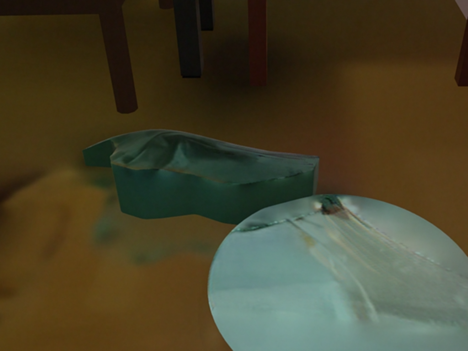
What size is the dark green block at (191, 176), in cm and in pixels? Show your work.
Real size ≈ 34.5 cm
Edges: (112, 171), (317, 184)
Size in pixels = √((317 - 112)² + (184 - 171)²) = 205 px
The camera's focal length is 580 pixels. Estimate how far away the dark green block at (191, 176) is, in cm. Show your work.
Depth = focal length × real size / size in pixels = 580 × 34.5 / 205 = 97.6 cm
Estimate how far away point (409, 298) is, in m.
0.80
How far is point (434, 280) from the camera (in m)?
0.83
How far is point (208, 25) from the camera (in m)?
1.62
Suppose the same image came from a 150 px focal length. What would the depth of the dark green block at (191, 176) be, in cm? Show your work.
Depth = focal length × real size / size in pixels = 150 × 34.5 / 205 = 25.2 cm
